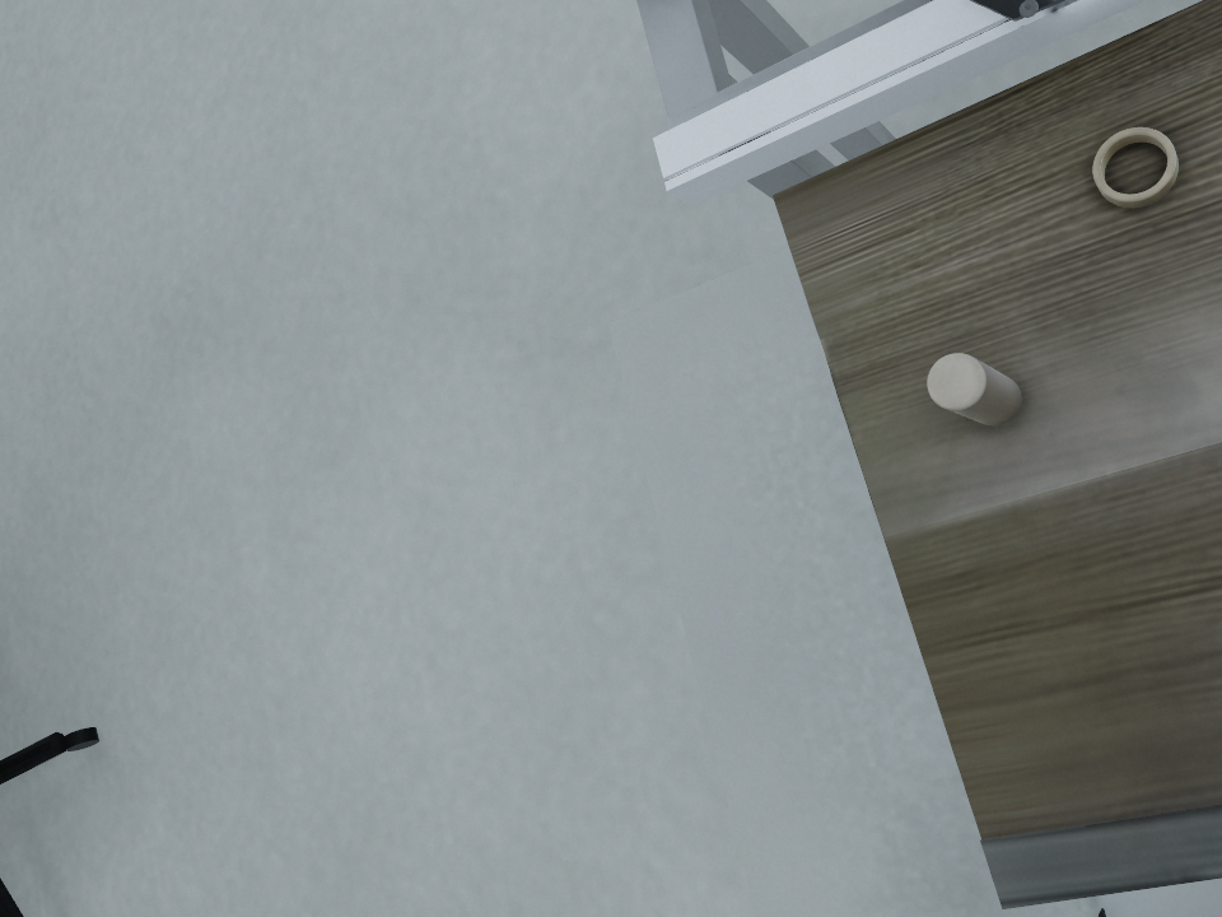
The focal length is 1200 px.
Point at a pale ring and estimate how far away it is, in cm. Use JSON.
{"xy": [1166, 185], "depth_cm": 63.2}
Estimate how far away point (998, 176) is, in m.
0.692
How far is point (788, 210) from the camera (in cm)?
75.9
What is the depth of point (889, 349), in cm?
71.9
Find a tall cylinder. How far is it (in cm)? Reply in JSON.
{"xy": [984, 386], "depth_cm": 60.2}
